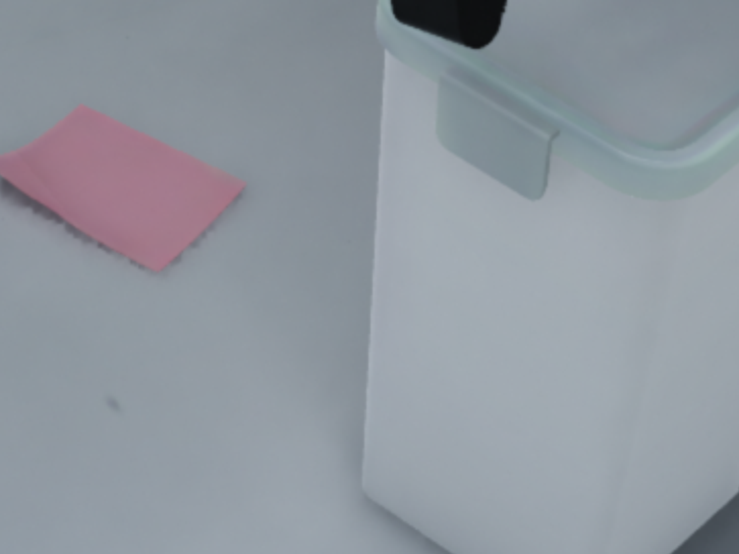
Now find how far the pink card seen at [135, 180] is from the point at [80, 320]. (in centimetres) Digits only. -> 6.2
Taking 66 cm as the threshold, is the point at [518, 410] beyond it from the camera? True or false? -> true
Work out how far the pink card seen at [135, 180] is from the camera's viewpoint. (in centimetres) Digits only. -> 109.8
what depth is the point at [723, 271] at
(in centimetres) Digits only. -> 91.2
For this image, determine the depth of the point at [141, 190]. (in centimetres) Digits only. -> 109.4
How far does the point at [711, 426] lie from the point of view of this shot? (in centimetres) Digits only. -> 97.0
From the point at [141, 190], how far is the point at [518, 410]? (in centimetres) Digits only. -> 20.0
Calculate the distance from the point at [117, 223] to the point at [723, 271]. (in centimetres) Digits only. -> 23.9
